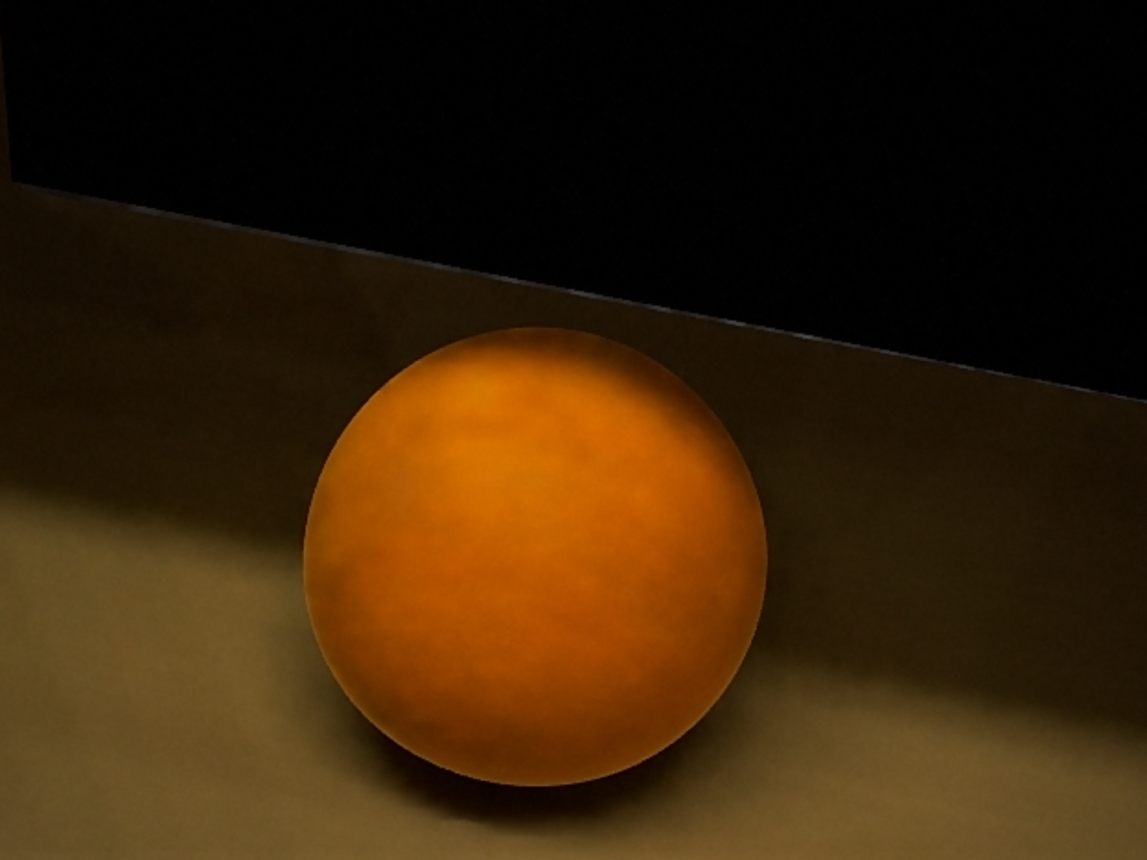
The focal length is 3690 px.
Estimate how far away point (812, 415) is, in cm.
39.2
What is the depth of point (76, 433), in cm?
39.4
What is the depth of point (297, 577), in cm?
37.0
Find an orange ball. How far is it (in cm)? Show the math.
Location: (494, 632)
Endpoints: (303, 557), (767, 557)
Apparent span = 767 − 303 = 464 px
Physical span ≈ 4.1 cm
Depth = focal length × physical span / apparent span = 3690 × 4.1 / 464 = 32.6 cm
